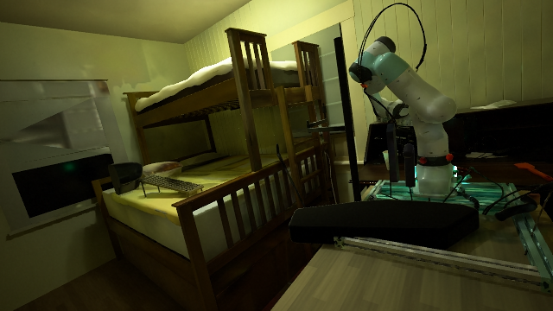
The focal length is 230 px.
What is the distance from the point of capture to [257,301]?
1540mm

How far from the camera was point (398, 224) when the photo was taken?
0.736 meters

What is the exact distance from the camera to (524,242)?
0.613m

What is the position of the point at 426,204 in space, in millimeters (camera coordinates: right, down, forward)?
(535, 174, 828)

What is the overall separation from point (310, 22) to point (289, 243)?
1.993m

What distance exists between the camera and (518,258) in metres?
0.599

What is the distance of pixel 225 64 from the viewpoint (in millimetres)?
1527

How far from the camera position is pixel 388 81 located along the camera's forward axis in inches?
37.51

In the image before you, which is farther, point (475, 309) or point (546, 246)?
point (546, 246)

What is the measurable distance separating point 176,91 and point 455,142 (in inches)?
85.33

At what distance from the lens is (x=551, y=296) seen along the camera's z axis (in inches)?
19.08

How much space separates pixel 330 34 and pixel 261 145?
1.472 metres

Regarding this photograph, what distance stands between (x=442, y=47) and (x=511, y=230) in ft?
4.803

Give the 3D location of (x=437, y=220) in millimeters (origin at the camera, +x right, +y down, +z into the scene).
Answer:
(496, 201, 714)

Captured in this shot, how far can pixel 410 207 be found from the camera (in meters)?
0.824

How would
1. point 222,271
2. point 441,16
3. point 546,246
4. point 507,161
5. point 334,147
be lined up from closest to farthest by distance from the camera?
point 546,246 < point 507,161 < point 222,271 < point 441,16 < point 334,147

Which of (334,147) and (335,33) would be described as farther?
(334,147)
